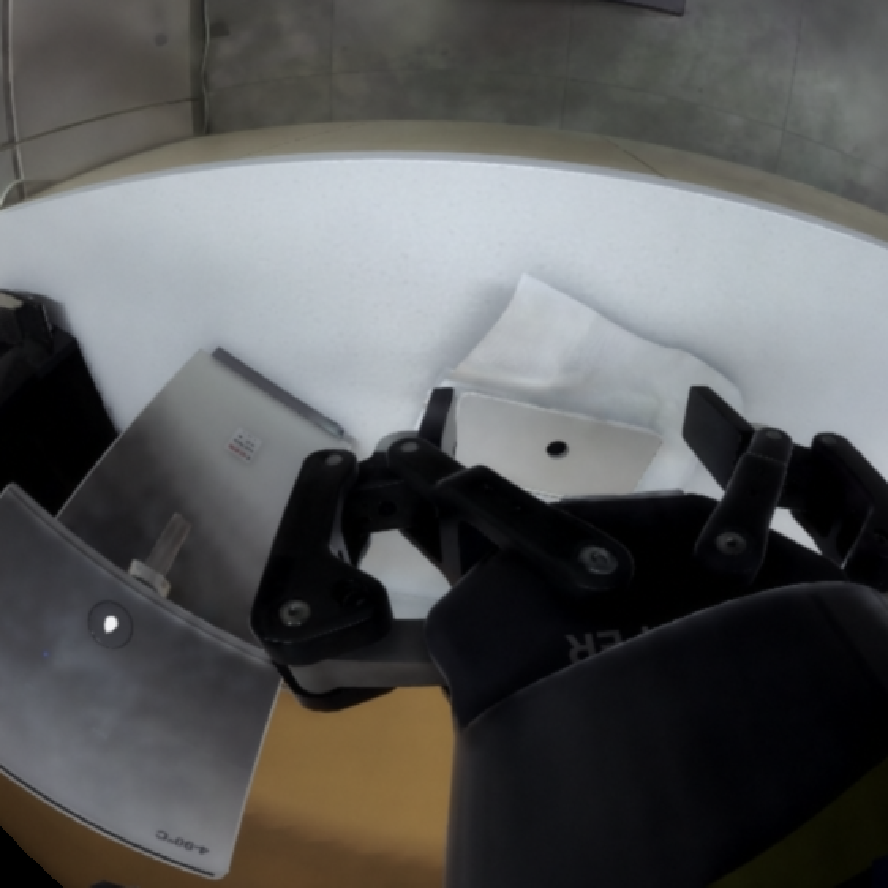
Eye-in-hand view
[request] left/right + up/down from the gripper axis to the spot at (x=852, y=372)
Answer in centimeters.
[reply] right 32.0 centimeters, then down 5.5 centimeters
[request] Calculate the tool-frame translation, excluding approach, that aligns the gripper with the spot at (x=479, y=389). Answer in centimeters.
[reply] left 3.7 centimeters, then down 7.8 centimeters
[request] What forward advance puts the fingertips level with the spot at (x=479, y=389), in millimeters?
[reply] 185 millimeters
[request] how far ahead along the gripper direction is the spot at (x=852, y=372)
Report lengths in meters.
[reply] 0.165 meters
